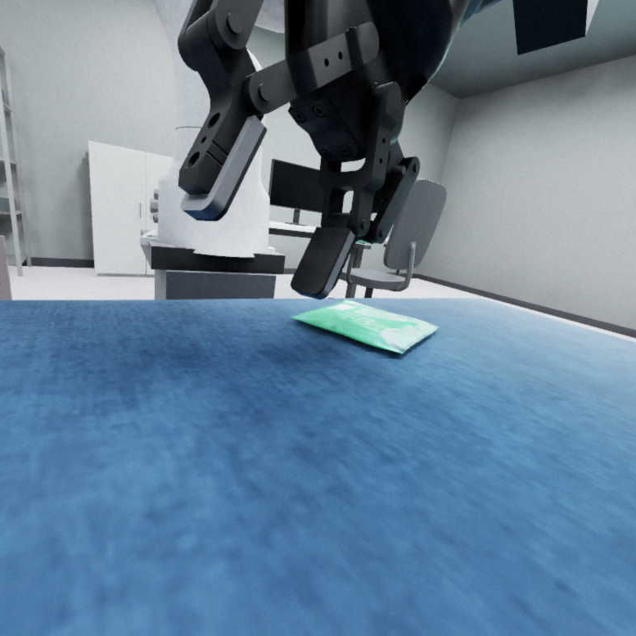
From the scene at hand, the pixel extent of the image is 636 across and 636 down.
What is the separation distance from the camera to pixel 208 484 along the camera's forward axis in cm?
9.1

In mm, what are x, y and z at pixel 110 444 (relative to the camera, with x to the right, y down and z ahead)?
(-66, 40, 98)

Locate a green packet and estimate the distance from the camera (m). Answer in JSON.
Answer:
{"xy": [363, 320], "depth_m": 0.242}

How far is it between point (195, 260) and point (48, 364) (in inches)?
10.44

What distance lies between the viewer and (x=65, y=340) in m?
0.159

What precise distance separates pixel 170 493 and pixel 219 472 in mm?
15

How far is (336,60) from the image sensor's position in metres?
0.122

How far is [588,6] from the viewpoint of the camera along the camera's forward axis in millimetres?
139

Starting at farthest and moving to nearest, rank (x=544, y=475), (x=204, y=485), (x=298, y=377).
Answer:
(x=298, y=377)
(x=544, y=475)
(x=204, y=485)

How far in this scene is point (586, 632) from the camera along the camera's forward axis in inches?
2.89

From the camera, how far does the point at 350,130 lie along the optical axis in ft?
0.480

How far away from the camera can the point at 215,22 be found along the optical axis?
9.1 centimetres

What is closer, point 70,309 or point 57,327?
point 57,327

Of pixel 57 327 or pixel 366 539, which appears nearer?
pixel 366 539

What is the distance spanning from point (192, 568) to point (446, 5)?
0.687ft

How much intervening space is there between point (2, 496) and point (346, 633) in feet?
0.286

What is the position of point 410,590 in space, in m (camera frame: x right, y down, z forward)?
(0.020, 0.061, 0.074)

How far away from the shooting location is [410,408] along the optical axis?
0.497 ft
